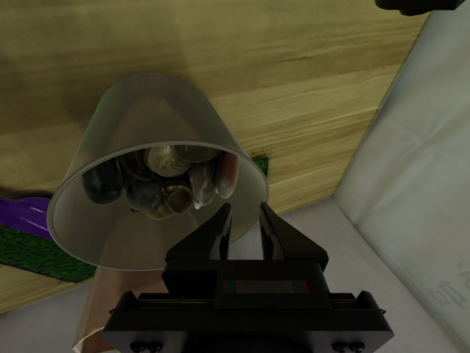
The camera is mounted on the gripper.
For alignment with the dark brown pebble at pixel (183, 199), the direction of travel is left.
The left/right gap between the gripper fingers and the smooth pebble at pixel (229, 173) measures 2 centimeters left.
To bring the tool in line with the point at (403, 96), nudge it right.
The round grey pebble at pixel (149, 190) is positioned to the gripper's left.
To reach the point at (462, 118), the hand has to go right.
